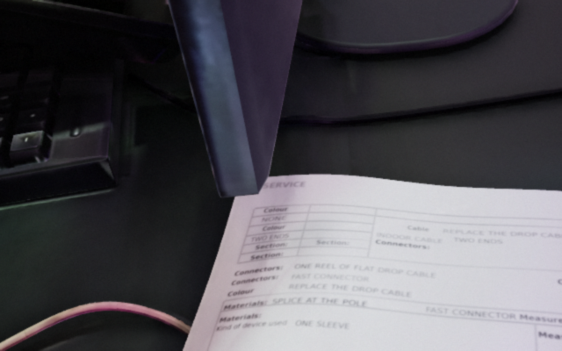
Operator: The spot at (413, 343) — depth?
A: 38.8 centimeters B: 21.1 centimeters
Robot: B
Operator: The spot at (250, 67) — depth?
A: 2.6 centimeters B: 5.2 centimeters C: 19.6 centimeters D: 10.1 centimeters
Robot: C
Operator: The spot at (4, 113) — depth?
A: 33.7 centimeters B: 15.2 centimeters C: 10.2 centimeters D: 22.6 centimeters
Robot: A
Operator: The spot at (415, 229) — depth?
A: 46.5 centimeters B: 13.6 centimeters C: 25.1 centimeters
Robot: C
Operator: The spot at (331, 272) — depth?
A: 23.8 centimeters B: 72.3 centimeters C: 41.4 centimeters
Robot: A
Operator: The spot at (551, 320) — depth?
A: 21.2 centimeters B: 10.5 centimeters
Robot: A
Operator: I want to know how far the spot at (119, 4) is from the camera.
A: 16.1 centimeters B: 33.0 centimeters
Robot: B
